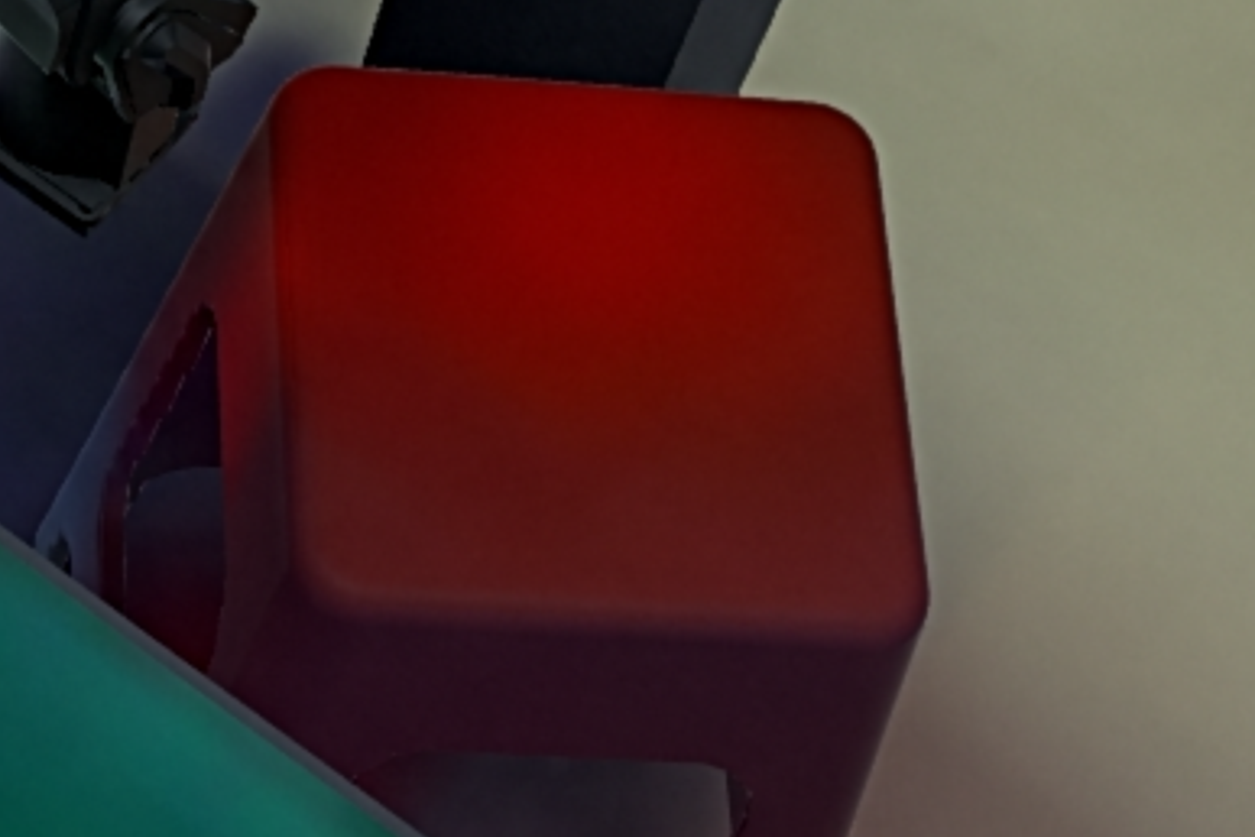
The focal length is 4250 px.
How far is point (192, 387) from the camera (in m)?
2.032
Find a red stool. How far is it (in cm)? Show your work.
Position in the image: (640, 387)
Edges: (431, 749), (781, 100)
Size in the image = sqrt((781 - 431)^2 + (749 - 100)^2) = 737 px
Actual size: about 32.0 cm
Depth = focal length * actual size / size in the image = 4250 * 32.0 / 737 = 184.5 cm
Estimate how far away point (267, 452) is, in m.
1.725
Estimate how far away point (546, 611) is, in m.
1.679
